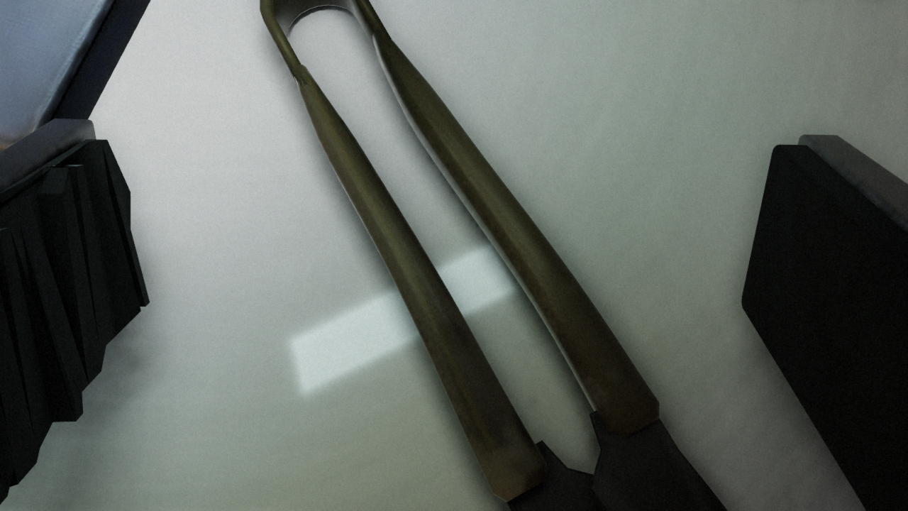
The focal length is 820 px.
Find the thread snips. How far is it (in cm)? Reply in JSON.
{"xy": [623, 424], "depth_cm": 9.0}
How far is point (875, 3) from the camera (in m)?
0.117
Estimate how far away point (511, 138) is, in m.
0.110
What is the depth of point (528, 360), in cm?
10.1
